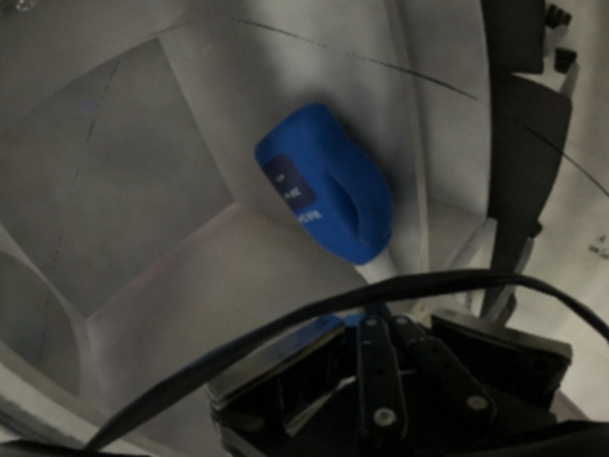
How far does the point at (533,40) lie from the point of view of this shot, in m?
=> ~0.178 metres.
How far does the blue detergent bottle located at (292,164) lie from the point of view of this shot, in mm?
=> ~177 millimetres.
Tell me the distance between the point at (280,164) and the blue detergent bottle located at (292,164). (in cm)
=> ~1.1 centimetres.
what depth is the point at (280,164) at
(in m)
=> ~0.185 metres.
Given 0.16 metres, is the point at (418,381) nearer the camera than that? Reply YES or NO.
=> YES.
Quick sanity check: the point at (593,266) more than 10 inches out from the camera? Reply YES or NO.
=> YES.
